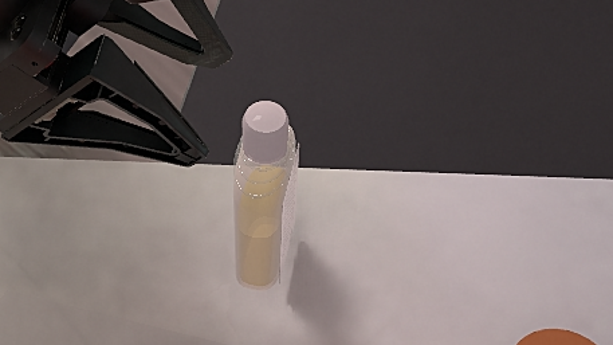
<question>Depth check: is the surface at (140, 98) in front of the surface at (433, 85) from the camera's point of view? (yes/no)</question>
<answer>yes</answer>
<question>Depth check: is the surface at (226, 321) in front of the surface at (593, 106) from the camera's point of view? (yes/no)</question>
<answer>yes</answer>
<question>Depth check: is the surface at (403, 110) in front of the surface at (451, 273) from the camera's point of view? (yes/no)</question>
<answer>no</answer>
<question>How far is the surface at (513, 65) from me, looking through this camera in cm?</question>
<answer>113.5</answer>
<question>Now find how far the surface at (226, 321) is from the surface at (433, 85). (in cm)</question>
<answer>53.9</answer>
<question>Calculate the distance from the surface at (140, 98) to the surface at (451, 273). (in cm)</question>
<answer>24.8</answer>
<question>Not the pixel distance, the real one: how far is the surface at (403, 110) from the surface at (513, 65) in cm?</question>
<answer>11.8</answer>
